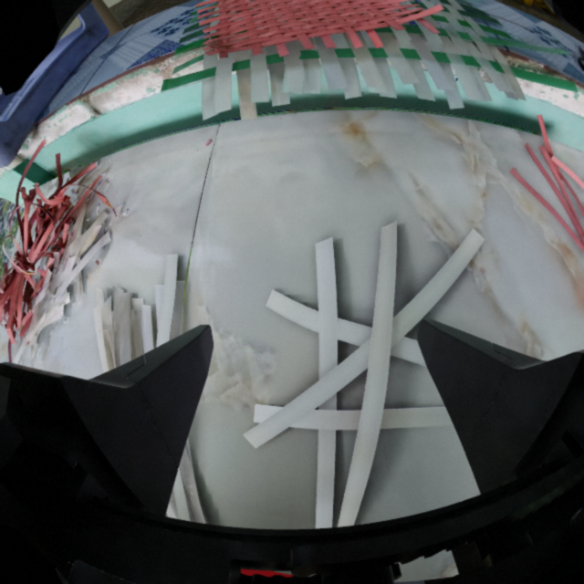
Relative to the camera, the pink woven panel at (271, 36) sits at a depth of 20 cm.
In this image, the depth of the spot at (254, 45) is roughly 20 cm.
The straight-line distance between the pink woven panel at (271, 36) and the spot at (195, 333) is 30 cm.
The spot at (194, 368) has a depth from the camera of 9 cm.
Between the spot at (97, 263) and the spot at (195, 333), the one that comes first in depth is the spot at (195, 333).
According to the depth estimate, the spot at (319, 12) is 20 cm from the camera.
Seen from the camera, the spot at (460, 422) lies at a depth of 8 cm.
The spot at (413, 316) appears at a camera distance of 24 cm.
